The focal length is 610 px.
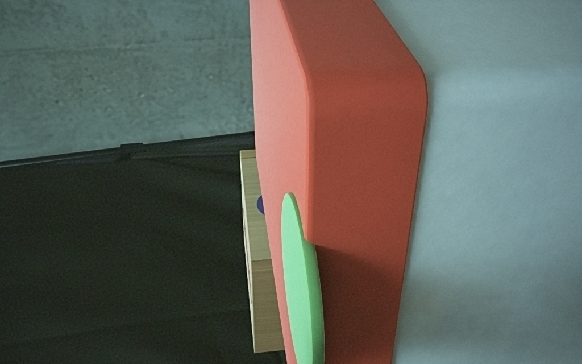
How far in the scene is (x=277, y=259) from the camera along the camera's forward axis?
20.5 cm

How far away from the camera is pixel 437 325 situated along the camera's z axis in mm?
144

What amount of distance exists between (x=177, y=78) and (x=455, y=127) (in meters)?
0.968

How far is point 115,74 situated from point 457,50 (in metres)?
0.974

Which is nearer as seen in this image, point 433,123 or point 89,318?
point 433,123

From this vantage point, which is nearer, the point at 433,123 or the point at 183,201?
the point at 433,123

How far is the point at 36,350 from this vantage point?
0.711 metres

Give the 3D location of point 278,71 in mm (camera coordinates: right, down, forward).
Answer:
(-3, -27, 149)

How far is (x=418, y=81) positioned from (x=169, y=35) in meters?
0.940

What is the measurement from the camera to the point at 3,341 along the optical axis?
72.5 cm

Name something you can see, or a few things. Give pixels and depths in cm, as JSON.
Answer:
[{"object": "green disc", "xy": [300, 313], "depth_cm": 13.2}]

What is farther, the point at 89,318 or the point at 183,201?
the point at 183,201

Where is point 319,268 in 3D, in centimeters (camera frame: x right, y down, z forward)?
(0.6, 1.8, 12.6)

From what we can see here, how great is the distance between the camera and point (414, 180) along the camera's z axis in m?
0.116

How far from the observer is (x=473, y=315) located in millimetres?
144

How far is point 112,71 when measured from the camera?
40.13 inches

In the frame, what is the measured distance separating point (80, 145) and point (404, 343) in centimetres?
103.6

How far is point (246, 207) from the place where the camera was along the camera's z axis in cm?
31.9
